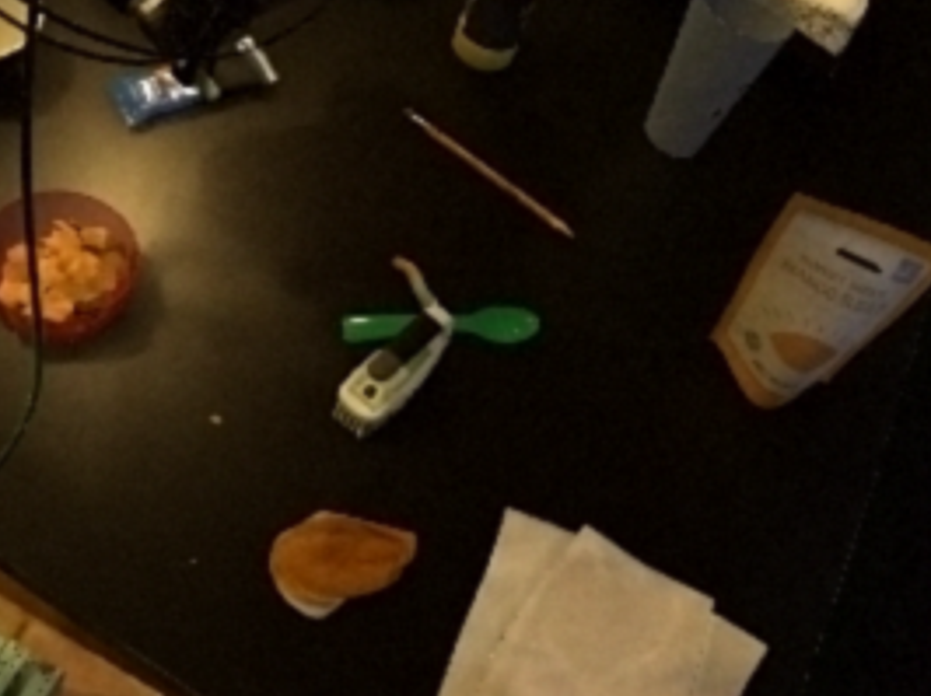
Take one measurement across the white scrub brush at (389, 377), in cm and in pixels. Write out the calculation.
True size ≈ 10.9 cm
Endpoints: (343, 424), (450, 317)
Size in pixels = √((450 - 343)² + (424 - 317)²) = 151 px
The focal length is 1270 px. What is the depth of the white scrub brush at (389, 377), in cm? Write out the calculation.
Distance = focal length × true size / size in pixels = 1270 × 10.9 / 151 = 91.7 cm
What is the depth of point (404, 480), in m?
0.89
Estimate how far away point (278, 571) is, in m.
0.83
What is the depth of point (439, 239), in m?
1.03
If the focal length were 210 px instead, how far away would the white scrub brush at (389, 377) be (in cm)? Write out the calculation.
Distance = focal length × true size / size in pixels = 210 × 10.9 / 151 = 15.2 cm
